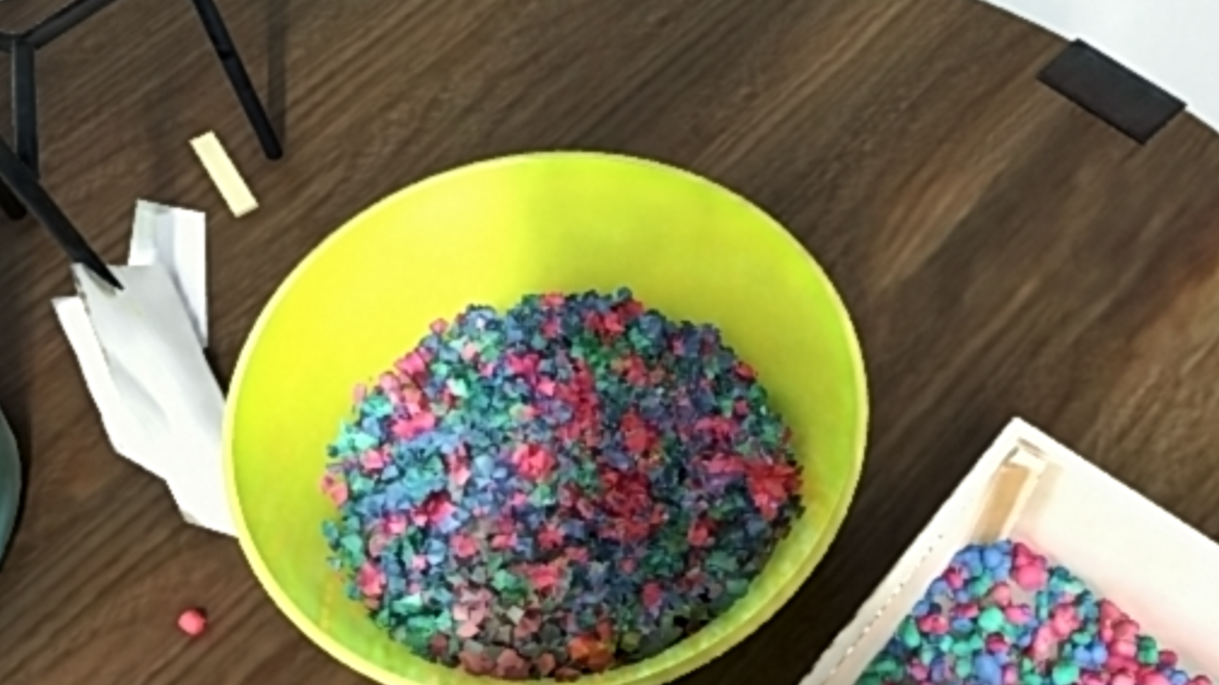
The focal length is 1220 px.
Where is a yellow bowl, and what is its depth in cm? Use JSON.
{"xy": [413, 235], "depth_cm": 37.2}
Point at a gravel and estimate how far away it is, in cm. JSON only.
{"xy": [597, 524], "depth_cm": 35.9}
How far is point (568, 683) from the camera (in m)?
0.316
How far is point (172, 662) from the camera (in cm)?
37.2
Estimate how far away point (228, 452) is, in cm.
32.6
